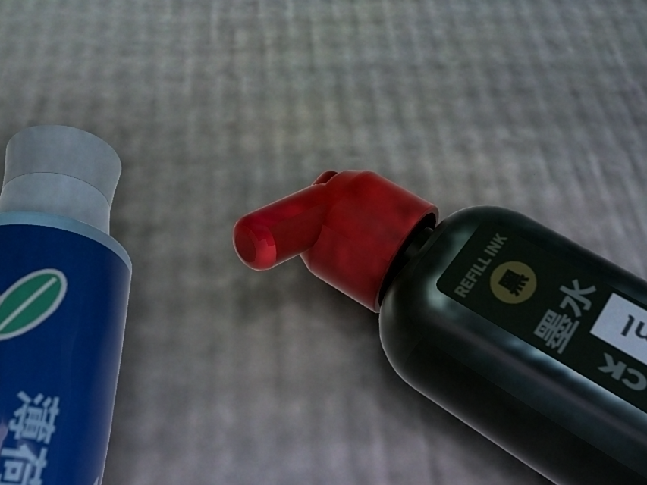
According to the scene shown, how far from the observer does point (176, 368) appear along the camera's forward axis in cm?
17.7

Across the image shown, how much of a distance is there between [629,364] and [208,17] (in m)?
0.171

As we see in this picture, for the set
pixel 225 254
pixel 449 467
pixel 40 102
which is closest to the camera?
pixel 449 467

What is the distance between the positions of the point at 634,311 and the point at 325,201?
6.8 centimetres

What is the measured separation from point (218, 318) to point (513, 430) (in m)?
0.074

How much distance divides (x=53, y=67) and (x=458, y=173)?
0.126m

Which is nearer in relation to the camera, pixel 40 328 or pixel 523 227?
pixel 40 328

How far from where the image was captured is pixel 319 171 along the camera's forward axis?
0.703 feet

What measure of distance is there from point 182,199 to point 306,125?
4.4 centimetres

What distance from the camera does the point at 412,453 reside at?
167 millimetres

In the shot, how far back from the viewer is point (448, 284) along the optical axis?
159mm

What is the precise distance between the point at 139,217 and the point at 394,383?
79 mm

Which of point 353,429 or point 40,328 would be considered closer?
point 40,328

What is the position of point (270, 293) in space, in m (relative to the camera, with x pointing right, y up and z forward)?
(-0.013, -0.013, 0.190)

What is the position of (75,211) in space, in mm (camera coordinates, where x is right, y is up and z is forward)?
(-52, 6, 164)

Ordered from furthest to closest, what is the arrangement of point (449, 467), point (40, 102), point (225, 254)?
point (40, 102), point (225, 254), point (449, 467)

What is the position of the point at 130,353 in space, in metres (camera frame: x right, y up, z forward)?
(-0.044, -0.026, 0.179)

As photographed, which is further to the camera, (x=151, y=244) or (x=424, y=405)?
(x=151, y=244)

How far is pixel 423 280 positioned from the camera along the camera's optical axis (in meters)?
0.160

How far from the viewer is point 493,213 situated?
171 mm

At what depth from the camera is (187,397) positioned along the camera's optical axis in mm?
173

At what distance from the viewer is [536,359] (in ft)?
0.491

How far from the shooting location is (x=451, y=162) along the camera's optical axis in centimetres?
21.8
